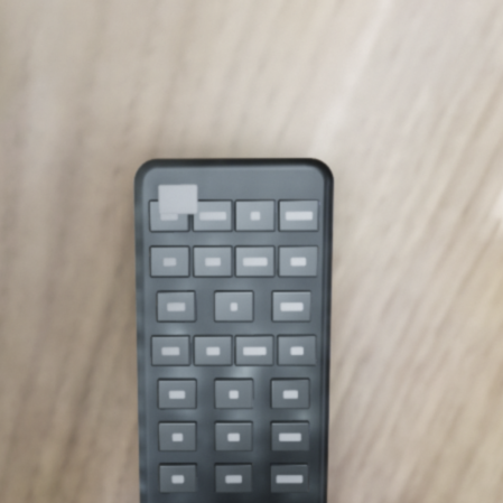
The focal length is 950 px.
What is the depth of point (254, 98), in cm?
20.7
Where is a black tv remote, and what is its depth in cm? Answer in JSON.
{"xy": [204, 306], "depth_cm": 19.7}
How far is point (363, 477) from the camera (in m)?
0.223
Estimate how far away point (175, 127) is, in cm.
20.8
